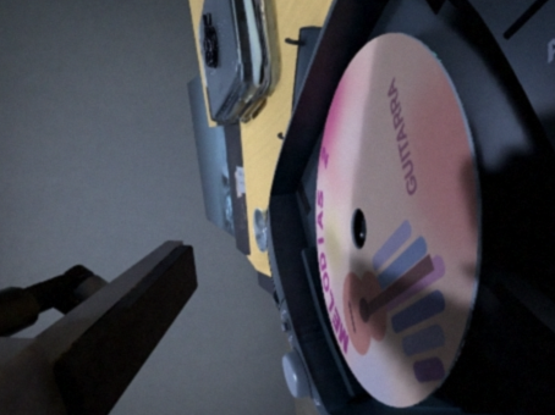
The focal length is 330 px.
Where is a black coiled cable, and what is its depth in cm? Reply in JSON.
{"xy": [212, 56], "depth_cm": 56.1}
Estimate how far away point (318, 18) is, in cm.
36.7
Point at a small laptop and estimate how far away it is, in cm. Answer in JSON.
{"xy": [232, 27], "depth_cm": 47.3}
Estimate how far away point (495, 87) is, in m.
0.08
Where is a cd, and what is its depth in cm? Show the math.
Location: (396, 127)
Edge pixels: (399, 33), (399, 407)
Apparent size = 407 - 33 = 374 px
Real size ≈ 10.4 cm
Distance = focal length * real size / apparent size = 330 * 10.4 / 374 = 9.2 cm
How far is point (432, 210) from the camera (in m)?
0.08
